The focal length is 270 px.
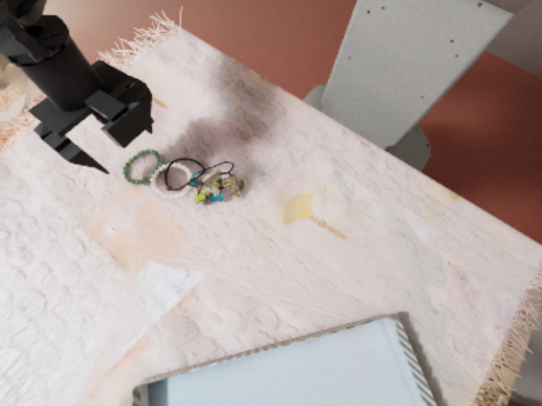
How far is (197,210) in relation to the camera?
0.405 meters

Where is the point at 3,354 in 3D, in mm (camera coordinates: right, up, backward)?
(-343, -193, -310)

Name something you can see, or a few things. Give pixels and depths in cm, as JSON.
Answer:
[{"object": "striped tray", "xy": [303, 388], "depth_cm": 33.2}]

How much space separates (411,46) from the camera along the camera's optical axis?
0.408m

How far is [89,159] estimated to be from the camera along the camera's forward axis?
0.306 metres

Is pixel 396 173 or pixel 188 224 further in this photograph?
pixel 396 173

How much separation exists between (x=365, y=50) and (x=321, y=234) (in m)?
0.306

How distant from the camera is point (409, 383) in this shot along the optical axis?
343 mm

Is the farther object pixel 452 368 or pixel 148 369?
pixel 452 368

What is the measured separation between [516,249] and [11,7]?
64.9cm

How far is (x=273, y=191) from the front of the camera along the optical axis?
0.429m

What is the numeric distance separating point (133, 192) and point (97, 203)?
0.055 metres

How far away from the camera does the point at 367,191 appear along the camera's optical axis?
1.458 feet

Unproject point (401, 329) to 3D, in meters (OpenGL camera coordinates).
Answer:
(0.156, -0.156, -0.338)

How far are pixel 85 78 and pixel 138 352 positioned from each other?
328mm

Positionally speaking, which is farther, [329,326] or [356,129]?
[356,129]

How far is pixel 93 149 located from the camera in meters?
0.425

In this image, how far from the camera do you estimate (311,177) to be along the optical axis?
1.457 ft
